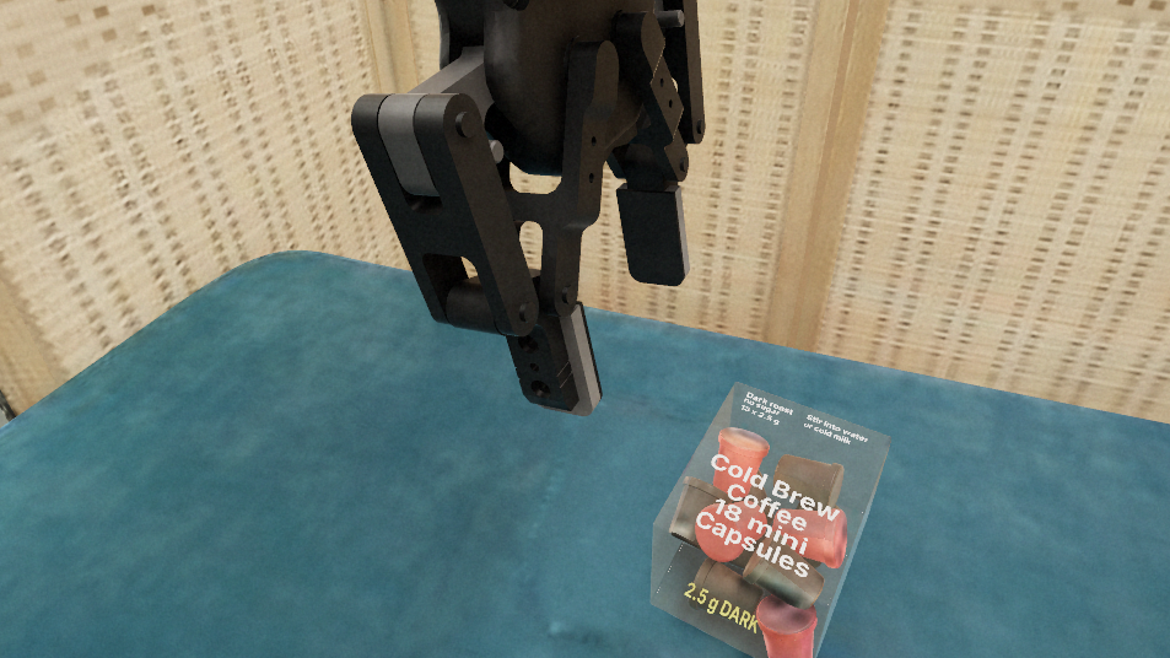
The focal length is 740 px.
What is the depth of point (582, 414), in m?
0.22
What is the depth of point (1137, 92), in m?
0.62
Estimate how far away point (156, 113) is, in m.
0.58
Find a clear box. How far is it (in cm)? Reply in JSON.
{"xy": [739, 555], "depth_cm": 33.4}
